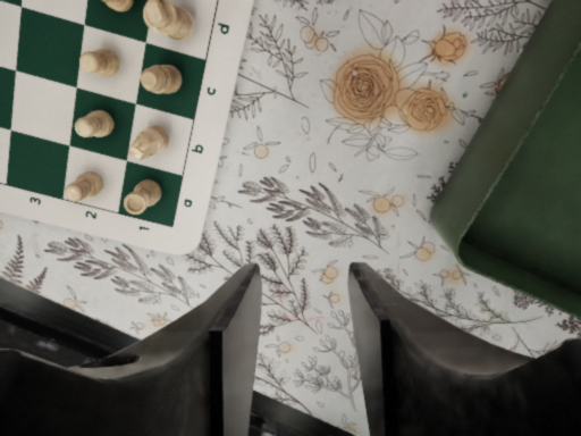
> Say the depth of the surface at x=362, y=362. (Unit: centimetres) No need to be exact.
Depth: 13 centimetres.
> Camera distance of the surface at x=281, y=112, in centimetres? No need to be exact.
The surface at x=281, y=112 sits about 29 centimetres away.
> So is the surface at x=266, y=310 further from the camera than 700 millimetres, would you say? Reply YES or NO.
NO
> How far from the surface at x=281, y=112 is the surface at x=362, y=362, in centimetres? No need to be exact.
They're about 20 centimetres apart.
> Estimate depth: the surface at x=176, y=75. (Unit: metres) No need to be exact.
Roughly 0.27 metres from the viewpoint.
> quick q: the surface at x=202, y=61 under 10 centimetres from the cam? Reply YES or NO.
NO
